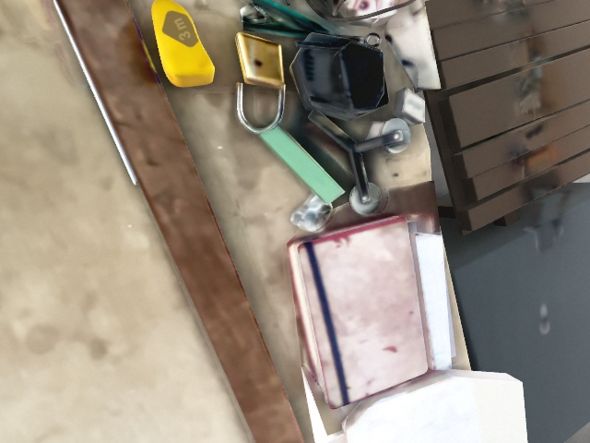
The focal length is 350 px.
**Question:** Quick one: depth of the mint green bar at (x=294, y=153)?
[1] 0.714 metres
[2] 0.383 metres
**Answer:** 2

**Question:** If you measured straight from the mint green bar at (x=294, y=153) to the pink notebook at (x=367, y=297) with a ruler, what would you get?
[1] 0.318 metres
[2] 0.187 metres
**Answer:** 2

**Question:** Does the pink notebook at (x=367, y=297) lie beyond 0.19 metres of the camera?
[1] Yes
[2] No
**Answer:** 1

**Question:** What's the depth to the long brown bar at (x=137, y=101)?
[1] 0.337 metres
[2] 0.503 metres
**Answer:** 1

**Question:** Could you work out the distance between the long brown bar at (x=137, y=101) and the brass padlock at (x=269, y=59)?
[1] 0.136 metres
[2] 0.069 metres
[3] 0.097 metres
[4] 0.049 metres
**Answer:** 1

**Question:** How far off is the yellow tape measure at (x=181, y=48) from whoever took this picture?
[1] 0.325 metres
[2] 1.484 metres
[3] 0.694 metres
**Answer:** 1

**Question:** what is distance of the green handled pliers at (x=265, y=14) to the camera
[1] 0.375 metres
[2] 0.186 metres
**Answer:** 1

